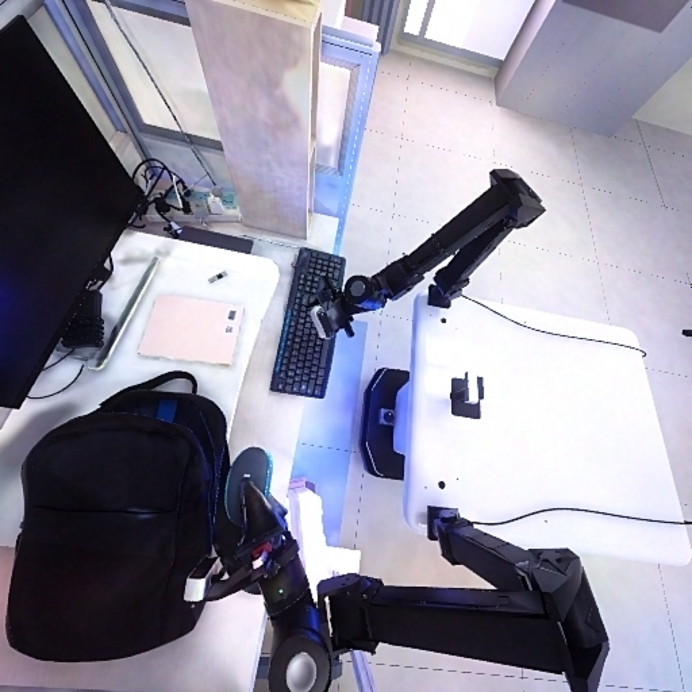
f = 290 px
The range from the camera to the book at column 200, row 335 is 70.1 centimeters.
Measured from the camera, the tall beige box at column 265, row 122 is 60.7 centimeters away.
The z-distance from the camera to point column 384, row 380 is 144.4 centimeters.
In this image, the depth of point column 268, row 141 is roughly 64.4 centimeters.
The straight-line distance between the book at column 200, row 335 and the tall beige box at column 265, row 122 is 49.5 centimeters.
Of point column 495, row 371 and point column 92, row 622, the more remote from the camera is point column 495, row 371.
Along the optical axis, point column 246, row 92 is offset behind point column 266, row 7 by 9.7 centimeters.
